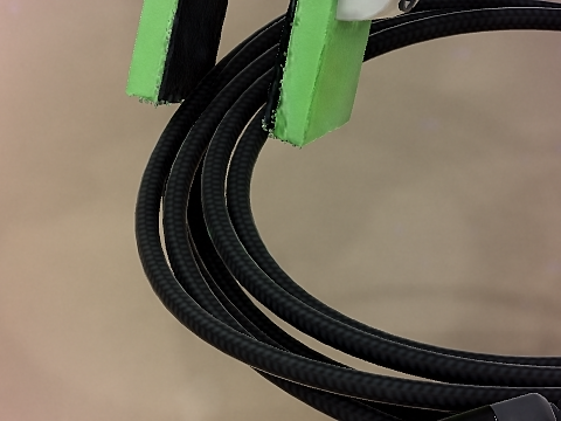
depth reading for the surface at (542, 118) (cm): 62.9
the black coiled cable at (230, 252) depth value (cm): 47.4
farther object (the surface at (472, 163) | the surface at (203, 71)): surface at (472, 163)
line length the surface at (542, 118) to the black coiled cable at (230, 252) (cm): 17.4
